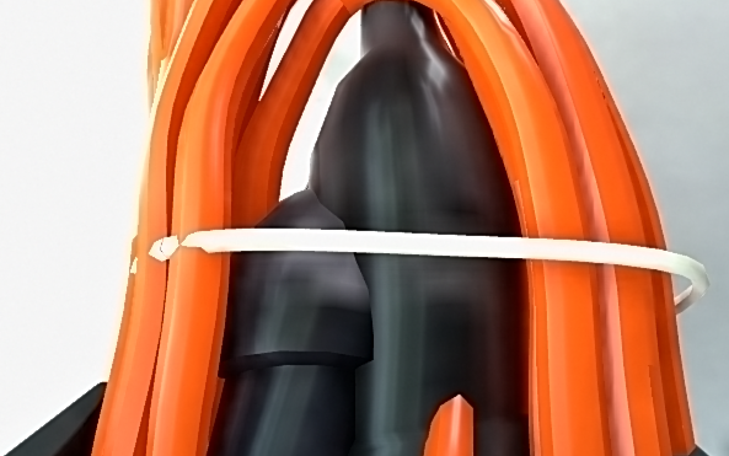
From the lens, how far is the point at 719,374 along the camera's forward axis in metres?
0.19

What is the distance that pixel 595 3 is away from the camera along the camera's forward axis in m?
0.22

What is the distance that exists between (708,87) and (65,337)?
180 millimetres

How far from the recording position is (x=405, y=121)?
9.3 cm

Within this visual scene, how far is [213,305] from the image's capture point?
0.281 ft

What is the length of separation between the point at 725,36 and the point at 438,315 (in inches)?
6.71

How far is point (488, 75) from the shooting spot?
9.3 cm

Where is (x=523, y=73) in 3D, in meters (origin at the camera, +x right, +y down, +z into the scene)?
(0.019, -0.018, 0.090)

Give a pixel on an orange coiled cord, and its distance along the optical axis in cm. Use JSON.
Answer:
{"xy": [306, 360], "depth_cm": 8.9}

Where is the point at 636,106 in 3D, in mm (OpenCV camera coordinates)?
(74, -33, 209)

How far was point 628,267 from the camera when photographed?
87 millimetres

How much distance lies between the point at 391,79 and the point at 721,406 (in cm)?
13.4

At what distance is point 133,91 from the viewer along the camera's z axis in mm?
211

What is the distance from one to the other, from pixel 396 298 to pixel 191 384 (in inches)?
0.94

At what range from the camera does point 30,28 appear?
0.22 metres
